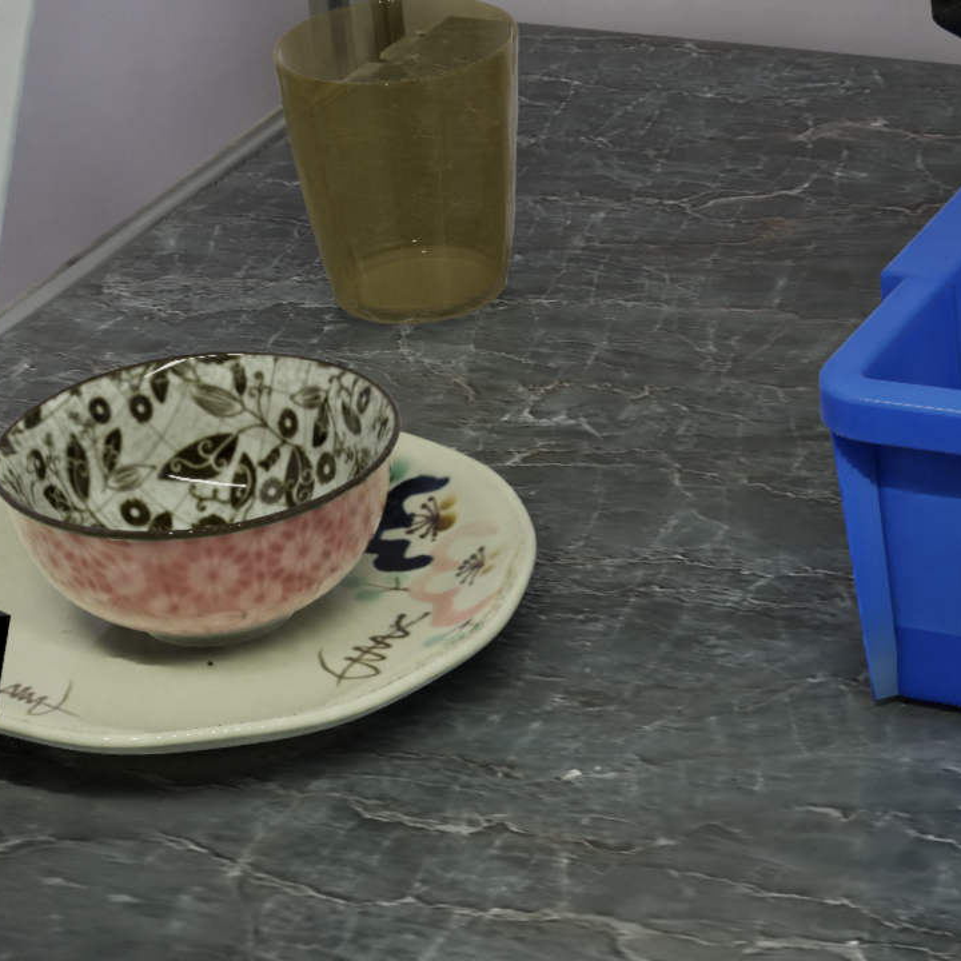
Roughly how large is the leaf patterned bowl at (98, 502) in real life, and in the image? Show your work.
True size ≈ 10.7 cm
Edge pixels: (2, 499), (385, 499)
Apparent size = 385 − 2 = 383 px
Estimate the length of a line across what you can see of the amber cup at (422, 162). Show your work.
True size ≈ 7.4 cm
Edge pixels: (295, 162), (514, 162)
Apparent size = 514 − 295 = 219 px
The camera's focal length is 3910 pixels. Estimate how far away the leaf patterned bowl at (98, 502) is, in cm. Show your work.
Distance from the camera = focal length × true size ÷ apparent size = 3910 × 10.7 ÷ 383 = 109.2 cm
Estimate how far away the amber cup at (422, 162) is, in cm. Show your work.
Distance from the camera = focal length × true size ÷ apparent size = 3910 × 7.4 ÷ 219 = 132.1 cm
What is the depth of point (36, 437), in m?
1.143
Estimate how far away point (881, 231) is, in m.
1.352
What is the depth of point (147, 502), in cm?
116.3
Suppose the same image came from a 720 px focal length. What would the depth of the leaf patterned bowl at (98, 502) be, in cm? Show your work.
Distance from the camera = focal length × true size ÷ apparent size = 720 × 10.7 ÷ 383 = 20.1 cm
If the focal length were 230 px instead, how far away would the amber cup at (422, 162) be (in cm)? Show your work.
Distance from the camera = focal length × true size ÷ apparent size = 230 × 7.4 ÷ 219 = 7.8 cm
